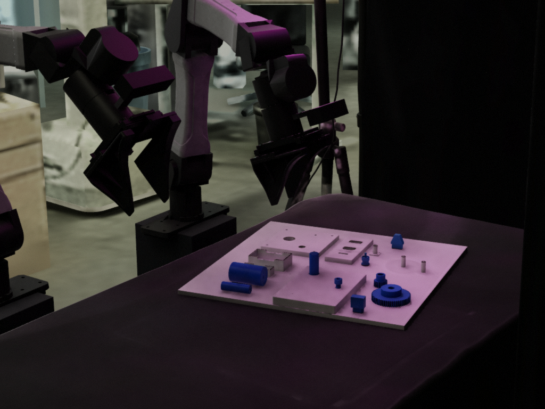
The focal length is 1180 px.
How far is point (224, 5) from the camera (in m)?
2.00
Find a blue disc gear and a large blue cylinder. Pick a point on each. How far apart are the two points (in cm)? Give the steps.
Blue disc gear: at (403, 298), depth ≈ 184.8 cm
Large blue cylinder: at (242, 271), depth ≈ 192.5 cm
Offset in the image plane ≈ 25.8 cm
Depth offset = 192.5 − 184.8 = 7.7 cm
Total distance = √(offset in the image plane² + depth offset²) = √(25.8² + 7.7²) = 26.9 cm
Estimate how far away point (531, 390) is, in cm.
51.4
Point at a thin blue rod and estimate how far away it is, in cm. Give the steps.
Pixel: (233, 288)
Edges: (220, 285), (251, 289)
Apparent size = √((251 − 220)² + (289 − 285)²) = 31 px
Actual size ≈ 5.1 cm
Depth = focal length × actual size / apparent size = 1180 × 5.1 / 31 = 194.1 cm
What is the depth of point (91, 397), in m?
1.57
